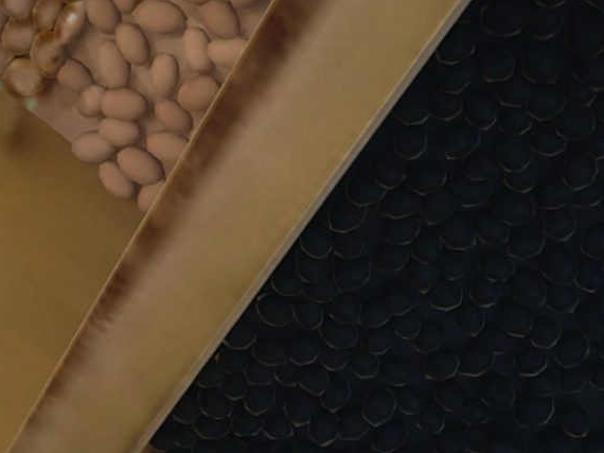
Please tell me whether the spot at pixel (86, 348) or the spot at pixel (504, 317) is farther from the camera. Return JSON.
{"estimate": "spot at pixel (504, 317)"}
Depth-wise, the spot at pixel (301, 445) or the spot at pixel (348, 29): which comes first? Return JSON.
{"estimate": "spot at pixel (348, 29)"}
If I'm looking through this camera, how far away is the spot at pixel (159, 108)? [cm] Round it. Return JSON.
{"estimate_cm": 33}
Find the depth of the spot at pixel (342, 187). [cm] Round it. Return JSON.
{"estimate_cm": 25}
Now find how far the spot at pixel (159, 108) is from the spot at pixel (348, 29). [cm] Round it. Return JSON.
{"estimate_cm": 22}
